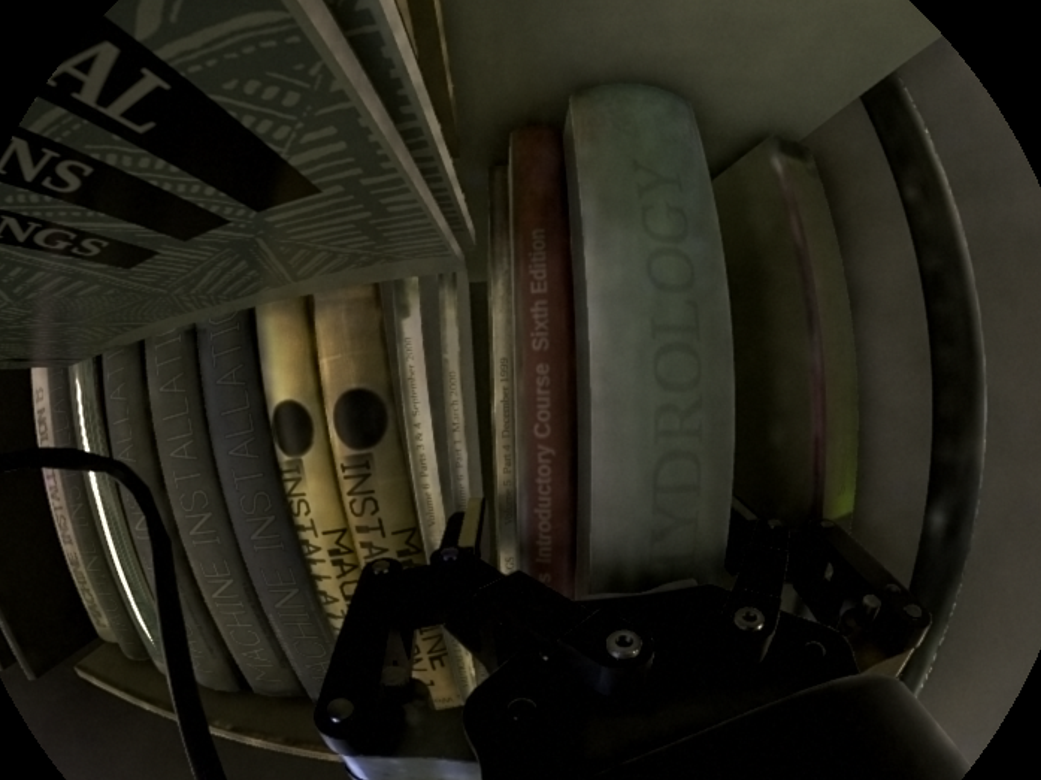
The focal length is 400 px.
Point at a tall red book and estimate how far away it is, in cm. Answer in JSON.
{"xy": [544, 399], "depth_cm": 11.6}
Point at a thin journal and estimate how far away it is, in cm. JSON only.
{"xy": [457, 389], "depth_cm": 15.0}
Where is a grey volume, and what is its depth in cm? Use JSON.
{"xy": [199, 460], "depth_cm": 14.4}
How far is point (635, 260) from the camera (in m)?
0.090
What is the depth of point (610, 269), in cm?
9.3
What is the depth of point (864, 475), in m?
0.103
